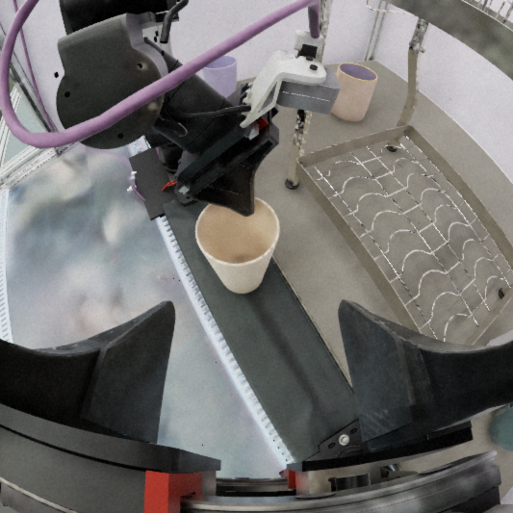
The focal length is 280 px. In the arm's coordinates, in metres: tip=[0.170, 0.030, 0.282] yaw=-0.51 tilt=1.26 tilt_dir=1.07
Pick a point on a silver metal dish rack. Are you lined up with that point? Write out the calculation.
Silver metal dish rack: pixel (455, 28)
Where the gripper would land if lowered vertically: (257, 349)
Error right in the picture ≈ 0.127 m
Error up in the picture ≈ 0.142 m
Picture right, in the arm's axes = (cos(yaw), sin(yaw)) = (cos(-0.51), sin(-0.51)) = (0.873, -0.488)
Picture up, in the arm's axes = (-sin(yaw), cos(yaw)) = (0.488, 0.873)
Move = error right · picture right + error up · picture up = 0.127 · (0.873, -0.488) + 0.142 · (0.488, 0.873) = (0.180, 0.062) m
New position = tip + move = (0.170, 0.030) + (0.180, 0.062) = (0.350, 0.092) m
Length of the move = √(0.180² + 0.062²) = 0.190 m
Lined up (within 0.02 m)? 0.190 ≥ 0.02, so no
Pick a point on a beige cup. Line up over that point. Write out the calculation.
Beige cup: pixel (245, 248)
Where the gripper would land if lowered vertically: (257, 349)
Error right in the picture ≈ -0.016 m
Error up in the picture ≈ 0.139 m
Picture right, in the arm's axes = (cos(yaw), sin(yaw)) = (cos(-0.51), sin(-0.51)) = (0.873, -0.488)
Picture up, in the arm's axes = (-sin(yaw), cos(yaw)) = (0.488, 0.873)
Move = error right · picture right + error up · picture up = -0.016 · (0.873, -0.488) + 0.139 · (0.488, 0.873) = (0.054, 0.129) m
New position = tip + move = (0.170, 0.030) + (0.054, 0.129) = (0.224, 0.159) m
Length of the move = √(0.054² + 0.129²) = 0.140 m
Lined up before moving (within 0.02 m)? 0.140 ≥ 0.02, so no
